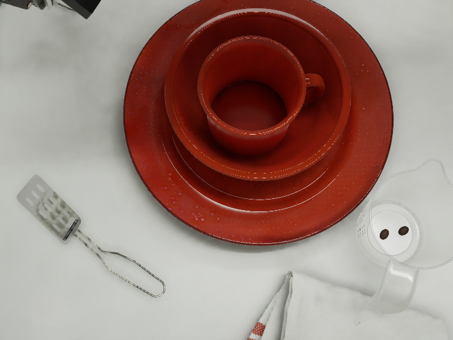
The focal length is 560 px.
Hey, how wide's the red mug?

My estimate is 0.092 meters.

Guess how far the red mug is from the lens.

Its depth is about 0.548 meters.

